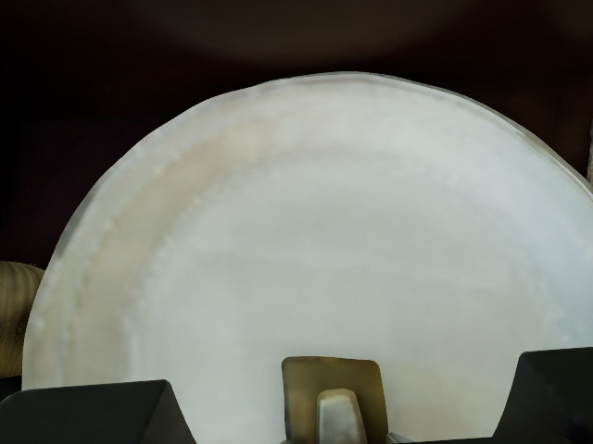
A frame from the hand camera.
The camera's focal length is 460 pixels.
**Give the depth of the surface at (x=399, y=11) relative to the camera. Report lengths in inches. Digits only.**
8.0

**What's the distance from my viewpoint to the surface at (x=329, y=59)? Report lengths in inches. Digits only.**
9.1

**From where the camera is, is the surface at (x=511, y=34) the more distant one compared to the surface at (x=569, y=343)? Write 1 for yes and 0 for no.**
1

